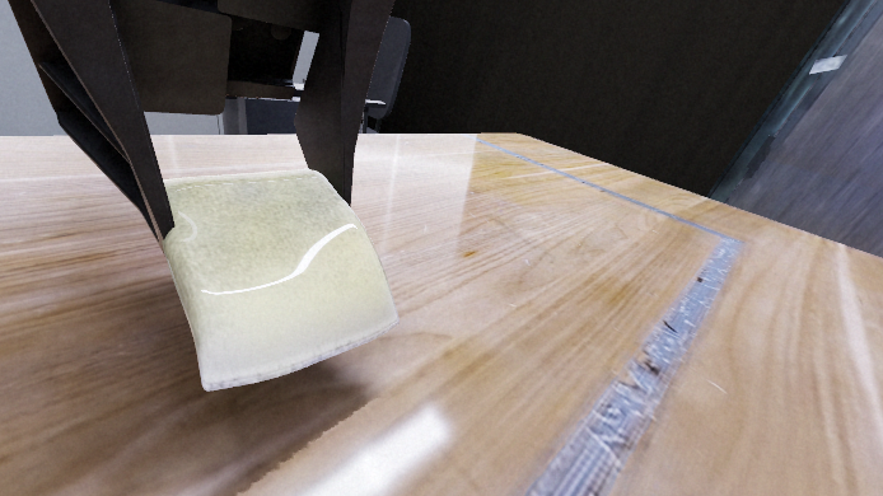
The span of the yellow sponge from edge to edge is seventy millimetres.
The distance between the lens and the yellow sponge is one hundred twenty-seven millimetres.
